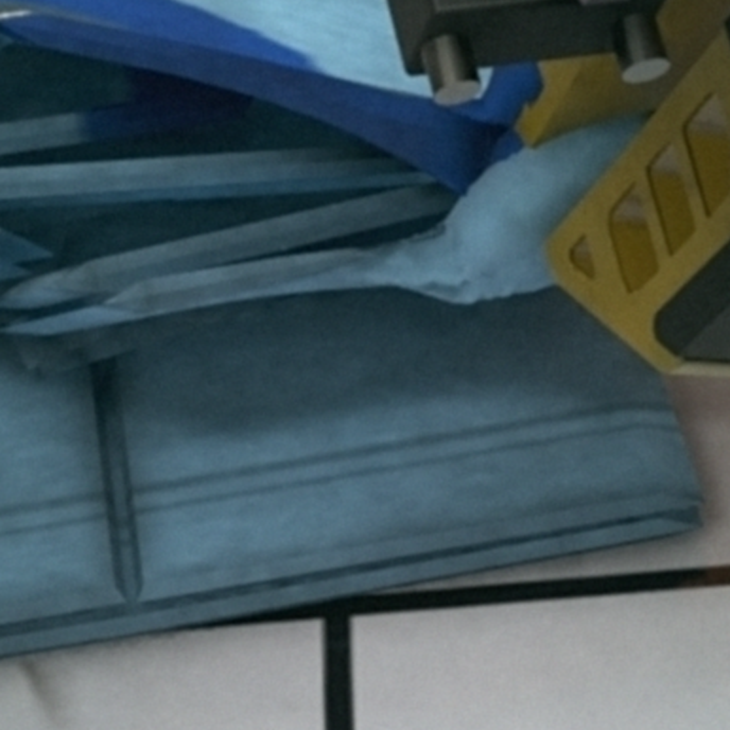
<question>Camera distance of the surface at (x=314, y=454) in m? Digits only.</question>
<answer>0.378</answer>
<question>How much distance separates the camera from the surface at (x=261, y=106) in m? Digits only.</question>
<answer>0.408</answer>
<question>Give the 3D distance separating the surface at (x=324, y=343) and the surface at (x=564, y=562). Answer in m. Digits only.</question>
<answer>0.050</answer>
